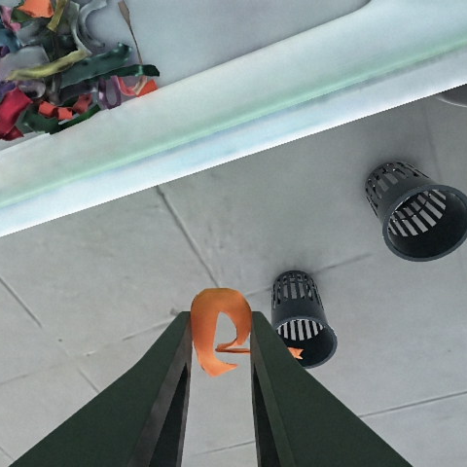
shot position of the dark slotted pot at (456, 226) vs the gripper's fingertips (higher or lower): higher
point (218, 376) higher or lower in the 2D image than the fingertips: lower
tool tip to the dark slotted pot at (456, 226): 336 millimeters
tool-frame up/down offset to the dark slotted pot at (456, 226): down by 88 millimeters
